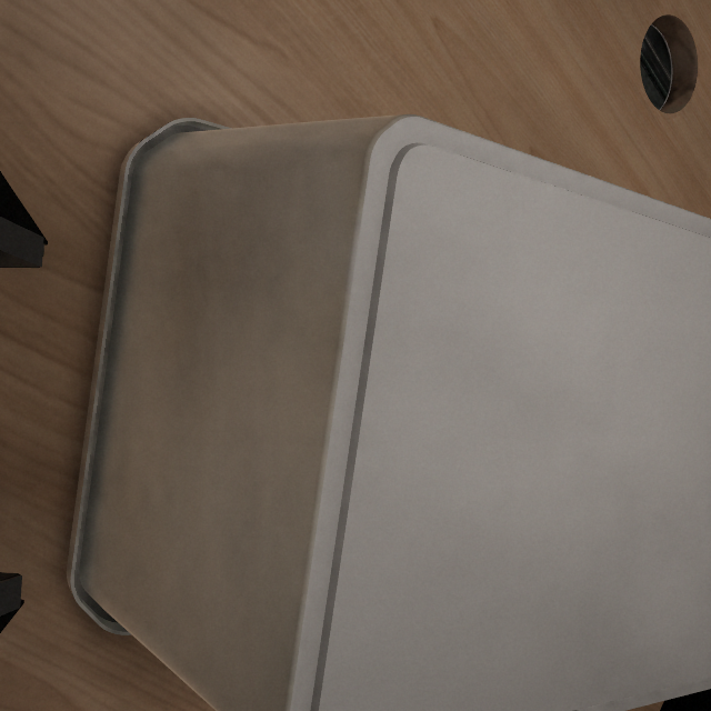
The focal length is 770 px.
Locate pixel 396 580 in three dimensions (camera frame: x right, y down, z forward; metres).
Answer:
(0.009, 0.050, 0.172)

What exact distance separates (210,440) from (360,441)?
0.173 feet

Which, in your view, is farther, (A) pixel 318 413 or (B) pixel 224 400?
(B) pixel 224 400

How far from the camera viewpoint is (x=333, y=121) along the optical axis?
181mm

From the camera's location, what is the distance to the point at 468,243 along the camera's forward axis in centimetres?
17.2

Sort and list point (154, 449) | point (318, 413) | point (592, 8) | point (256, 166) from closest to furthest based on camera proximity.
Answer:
point (318, 413)
point (256, 166)
point (154, 449)
point (592, 8)

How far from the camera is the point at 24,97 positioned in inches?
9.29

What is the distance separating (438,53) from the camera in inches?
12.61

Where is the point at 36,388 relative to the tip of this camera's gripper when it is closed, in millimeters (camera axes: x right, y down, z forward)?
(-26, -2, 90)

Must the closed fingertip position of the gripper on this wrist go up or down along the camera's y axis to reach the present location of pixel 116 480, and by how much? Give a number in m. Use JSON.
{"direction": "down", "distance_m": 0.027}

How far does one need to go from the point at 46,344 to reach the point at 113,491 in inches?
2.04

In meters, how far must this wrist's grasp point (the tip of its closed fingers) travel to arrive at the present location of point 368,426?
0.079

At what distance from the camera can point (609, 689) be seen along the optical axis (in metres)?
0.221

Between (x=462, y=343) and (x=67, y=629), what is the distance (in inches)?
6.99

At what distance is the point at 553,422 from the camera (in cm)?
19.5

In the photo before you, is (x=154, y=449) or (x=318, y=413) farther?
(x=154, y=449)

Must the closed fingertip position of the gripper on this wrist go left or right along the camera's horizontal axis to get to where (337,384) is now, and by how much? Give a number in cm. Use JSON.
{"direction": "right", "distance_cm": 7.2}

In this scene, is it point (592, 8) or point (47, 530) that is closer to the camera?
point (47, 530)

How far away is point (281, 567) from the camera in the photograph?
169 mm

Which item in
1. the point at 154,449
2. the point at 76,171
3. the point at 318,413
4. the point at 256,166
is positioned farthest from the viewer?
the point at 76,171

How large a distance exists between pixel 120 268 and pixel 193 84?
68 mm

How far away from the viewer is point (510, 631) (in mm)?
195

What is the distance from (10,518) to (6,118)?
0.409 feet

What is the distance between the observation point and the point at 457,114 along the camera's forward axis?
0.329 metres

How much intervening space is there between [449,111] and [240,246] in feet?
0.548

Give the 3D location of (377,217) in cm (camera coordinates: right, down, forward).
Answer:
(0.4, -2.9, 16.0)

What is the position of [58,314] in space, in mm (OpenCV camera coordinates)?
(-95, -13, 249)
